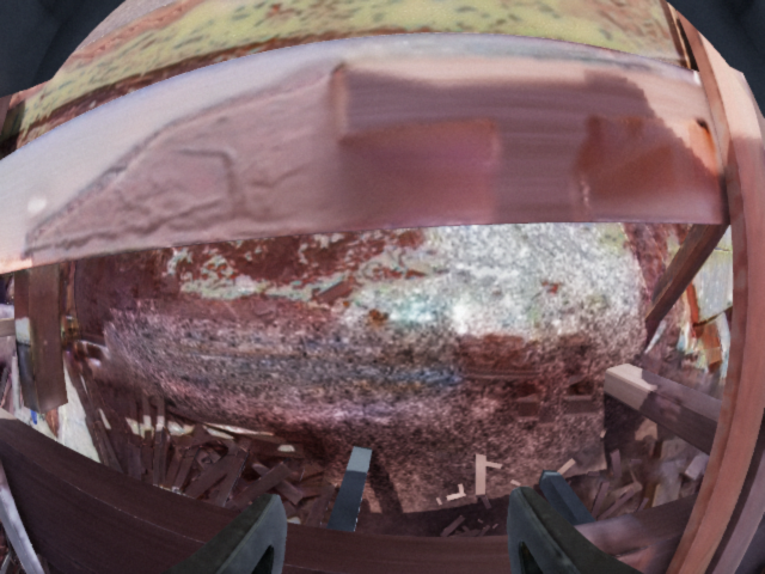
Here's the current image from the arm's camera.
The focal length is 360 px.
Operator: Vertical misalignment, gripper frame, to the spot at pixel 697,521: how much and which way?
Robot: 95 mm down
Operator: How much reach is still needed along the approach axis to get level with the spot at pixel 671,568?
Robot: about 9 mm
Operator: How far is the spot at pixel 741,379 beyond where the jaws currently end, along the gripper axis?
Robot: about 42 mm
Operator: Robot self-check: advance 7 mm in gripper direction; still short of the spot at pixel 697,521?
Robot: yes
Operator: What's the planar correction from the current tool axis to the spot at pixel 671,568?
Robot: 194 mm to the right, then 140 mm down
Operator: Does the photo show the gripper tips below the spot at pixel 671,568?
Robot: no
